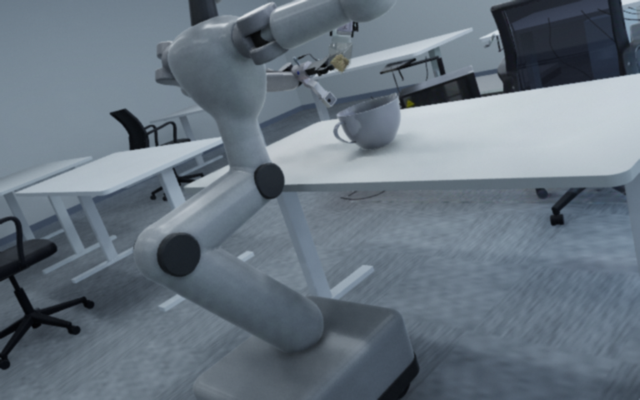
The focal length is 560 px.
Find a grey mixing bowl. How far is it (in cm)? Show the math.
Pixel: (384, 112)
Edge pixels: (334, 135), (400, 116)
Apparent size = √((400 - 334)² + (135 - 116)²) = 69 px
Actual size ≈ 21.8 cm
Depth = focal length · actual size / apparent size = 560 · 21.8 / 69 = 176.9 cm
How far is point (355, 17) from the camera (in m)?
1.221
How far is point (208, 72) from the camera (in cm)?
146.2
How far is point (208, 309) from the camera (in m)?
1.542
